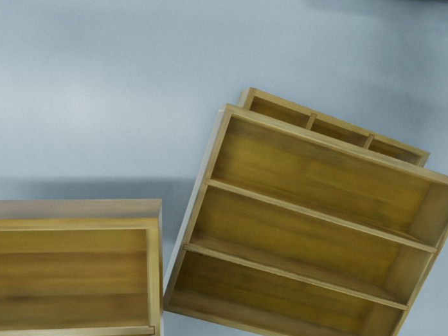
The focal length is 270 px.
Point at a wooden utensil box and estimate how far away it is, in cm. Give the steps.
Position in the image: (286, 197)
Edges: (188, 204), (424, 281)
Span in the image = sqrt((424 - 188)**2 + (281 - 204)**2) = 248 px
Physical span ~ 25.7 cm
Distance = focal length * physical span / span in the image = 270 * 25.7 / 248 = 28.0 cm
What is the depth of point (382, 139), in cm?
28.4
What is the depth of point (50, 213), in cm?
15.8
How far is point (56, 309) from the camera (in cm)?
18.0
